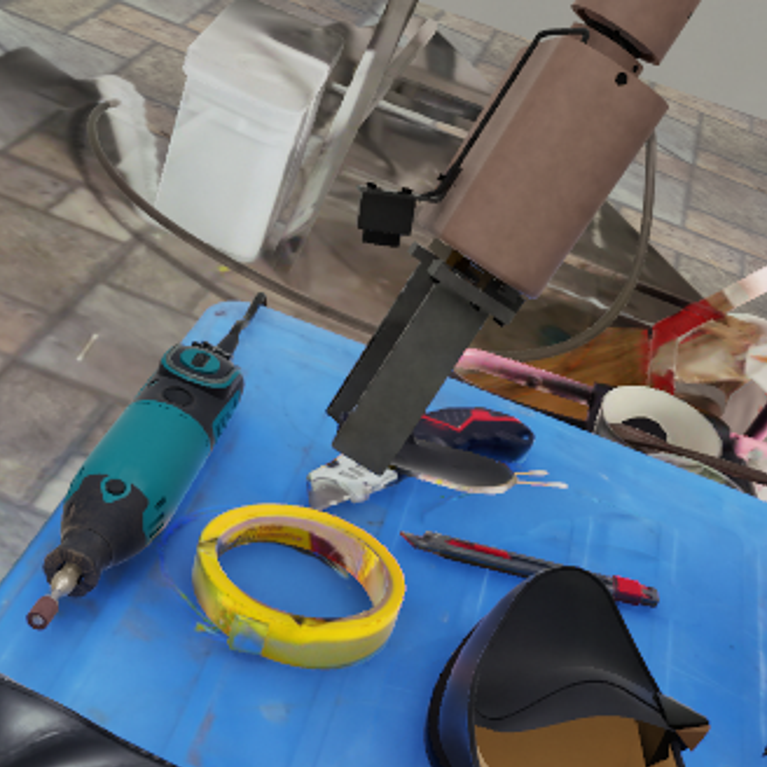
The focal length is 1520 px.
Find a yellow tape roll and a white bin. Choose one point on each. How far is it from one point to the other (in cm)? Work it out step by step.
Yellow tape roll: at (347, 644), depth ≈ 69.8 cm
White bin: at (216, 150), depth ≈ 206.3 cm
Gap in the image plane ≈ 56.2 cm
Depth gap = 206.3 - 69.8 = 136.5 cm
Total distance = √(gap in the image plane² + depth gap²) = √(56.2² + 136.5²) = 147.6 cm
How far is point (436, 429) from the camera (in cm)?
86.7
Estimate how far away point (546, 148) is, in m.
0.604
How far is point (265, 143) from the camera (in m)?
2.046
